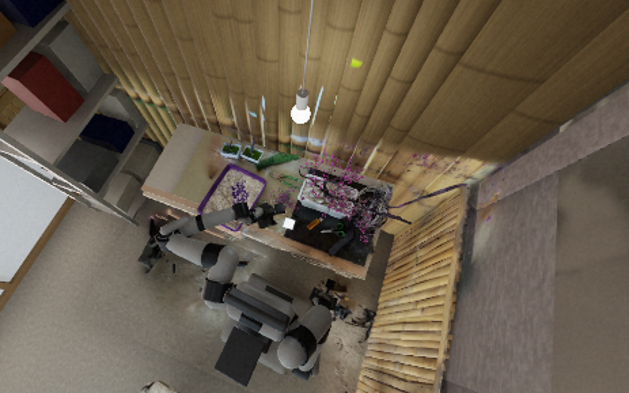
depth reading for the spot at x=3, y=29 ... 0.922 m
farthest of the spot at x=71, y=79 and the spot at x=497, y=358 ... the spot at x=71, y=79
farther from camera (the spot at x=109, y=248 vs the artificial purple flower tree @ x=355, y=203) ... the spot at x=109, y=248
